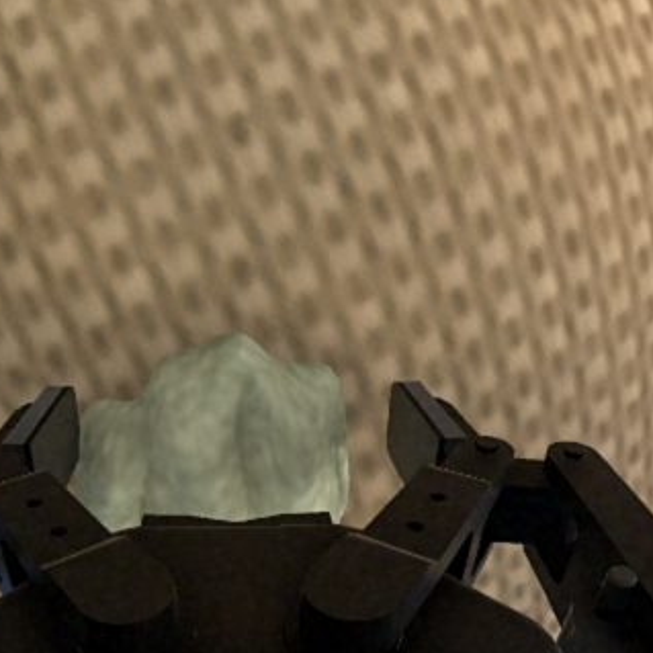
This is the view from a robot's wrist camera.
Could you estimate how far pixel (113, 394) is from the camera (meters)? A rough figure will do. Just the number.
0.15
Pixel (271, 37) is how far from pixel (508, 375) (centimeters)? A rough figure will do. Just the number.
12
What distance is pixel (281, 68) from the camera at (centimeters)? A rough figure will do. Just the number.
14
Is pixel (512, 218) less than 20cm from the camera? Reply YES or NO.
YES
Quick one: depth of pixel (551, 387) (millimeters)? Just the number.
180
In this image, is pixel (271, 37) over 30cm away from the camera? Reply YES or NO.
NO
